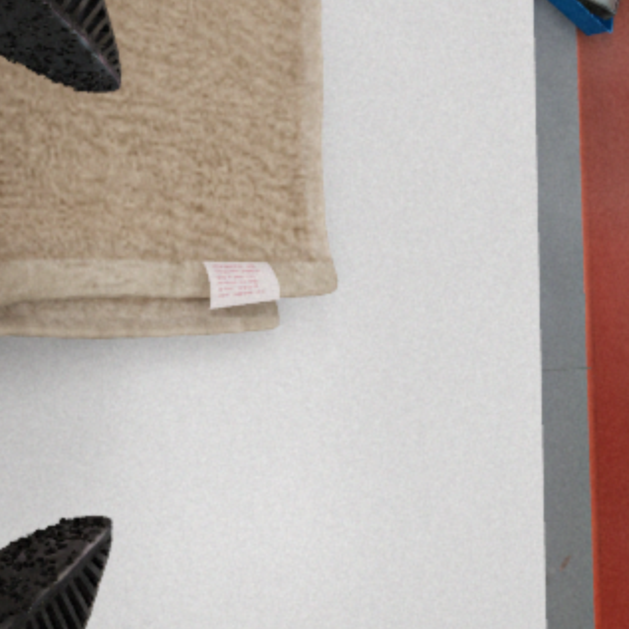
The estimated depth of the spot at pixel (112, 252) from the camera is 278 millimetres.
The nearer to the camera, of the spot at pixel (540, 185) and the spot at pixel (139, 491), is the spot at pixel (139, 491).
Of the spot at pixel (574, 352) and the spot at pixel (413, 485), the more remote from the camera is the spot at pixel (574, 352).
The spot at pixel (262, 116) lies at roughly 315 millimetres from the camera.
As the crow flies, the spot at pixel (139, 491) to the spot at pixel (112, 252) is 88 millimetres.
